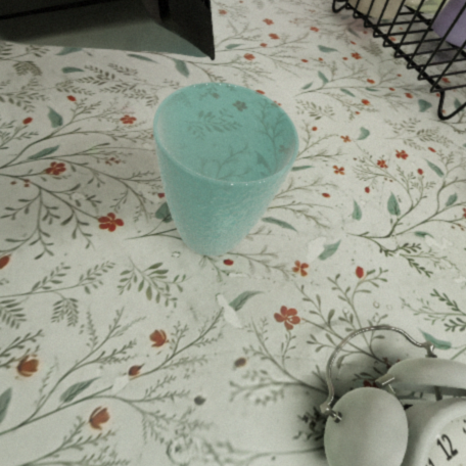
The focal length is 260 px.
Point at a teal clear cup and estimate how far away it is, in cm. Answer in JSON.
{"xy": [210, 145], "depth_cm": 18.6}
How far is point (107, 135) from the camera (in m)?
0.255
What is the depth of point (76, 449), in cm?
15.1
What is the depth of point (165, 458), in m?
0.155
